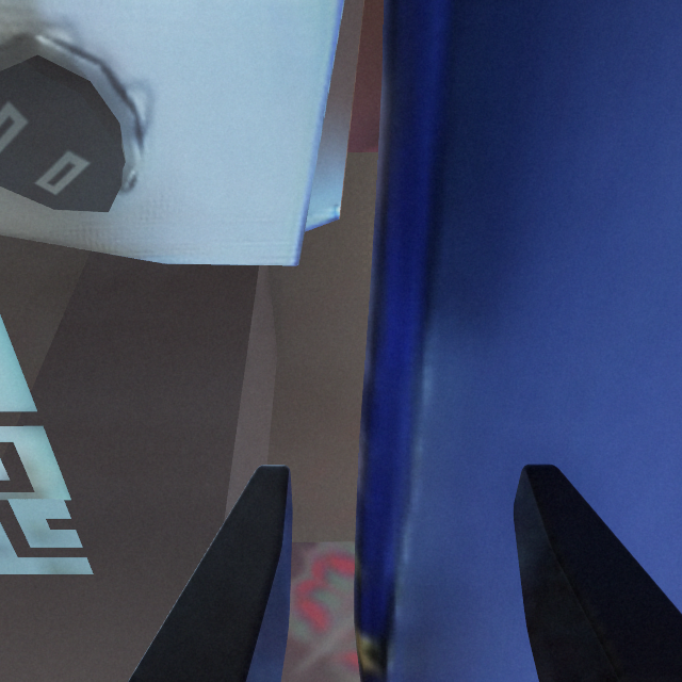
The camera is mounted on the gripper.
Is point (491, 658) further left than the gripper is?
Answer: nope
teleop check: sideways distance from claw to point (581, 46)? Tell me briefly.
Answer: The sideways correction needed to align the end effector with point (581, 46) is 0.016 m right.
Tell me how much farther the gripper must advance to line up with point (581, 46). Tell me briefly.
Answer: Along the tool axis, point (581, 46) sits beyond the tool tip by 0.014 m.
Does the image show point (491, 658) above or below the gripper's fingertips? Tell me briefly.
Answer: Point (491, 658) appears below the gripper's fingertips in the image.
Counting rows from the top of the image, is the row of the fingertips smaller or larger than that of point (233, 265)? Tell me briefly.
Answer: The row number is larger for the fingertips.
